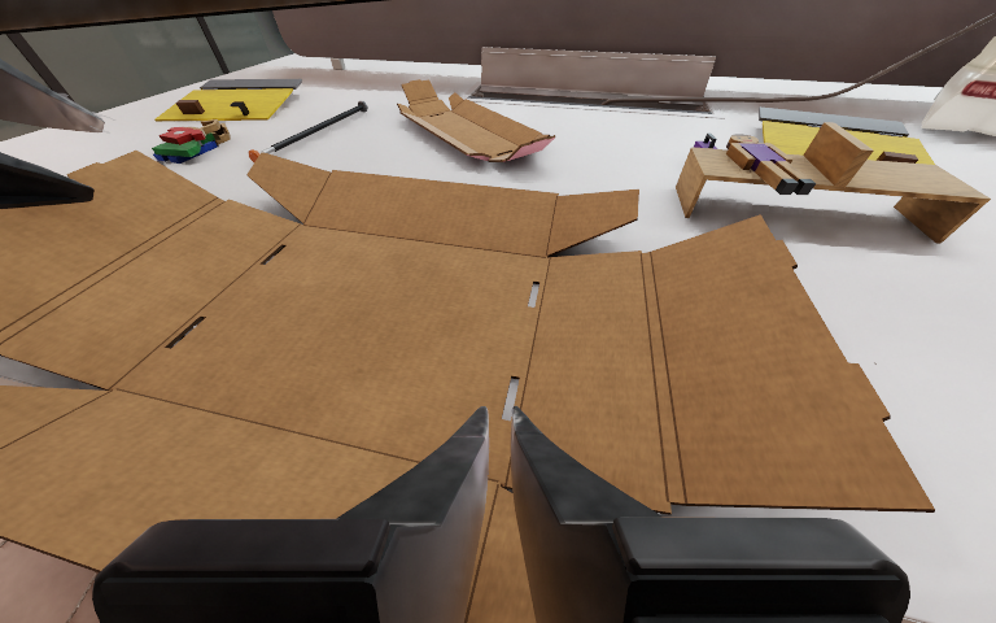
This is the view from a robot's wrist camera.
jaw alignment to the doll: Right: 8.0in and up: 4.0in.
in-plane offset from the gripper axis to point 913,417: Right: 8.0in and down: 1.3in.
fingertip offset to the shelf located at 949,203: Right: 13.7in, up: 2.8in and forward: 7.0in.
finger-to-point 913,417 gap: 8.4in.
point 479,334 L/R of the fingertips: Left.
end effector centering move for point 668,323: Right: 3.5in and up: 0.3in.
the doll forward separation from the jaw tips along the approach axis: 7.4in.
